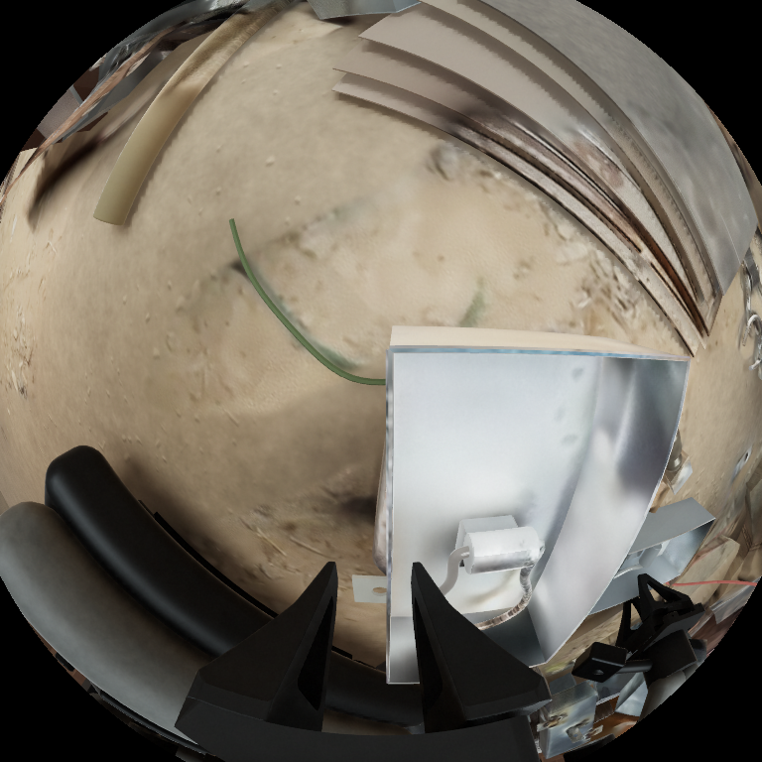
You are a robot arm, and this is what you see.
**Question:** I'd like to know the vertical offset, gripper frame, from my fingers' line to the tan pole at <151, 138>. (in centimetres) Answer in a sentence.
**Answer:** Move 26.1cm up.

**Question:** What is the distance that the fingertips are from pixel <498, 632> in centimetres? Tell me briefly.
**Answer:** Around 11.9cm, I'd say.

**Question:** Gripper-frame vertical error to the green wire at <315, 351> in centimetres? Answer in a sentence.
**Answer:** It's 7.7cm up.

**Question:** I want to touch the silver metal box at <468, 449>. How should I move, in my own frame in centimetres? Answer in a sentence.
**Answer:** Move the gripper 4.1cm to the right, 4.4cm up and 2.7cm forward.

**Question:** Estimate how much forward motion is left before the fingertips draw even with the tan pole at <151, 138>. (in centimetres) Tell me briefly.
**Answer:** 8.4cm or so.

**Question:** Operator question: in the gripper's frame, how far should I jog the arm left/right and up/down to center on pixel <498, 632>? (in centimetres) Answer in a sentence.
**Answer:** The sideways and vertical offset from the gripper's axis to pixel <498, 632> is 7.9cm to the right and 8.8cm down.

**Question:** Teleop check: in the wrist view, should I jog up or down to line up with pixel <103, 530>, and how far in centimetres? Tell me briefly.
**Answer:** 3.2cm down in the tool frame.

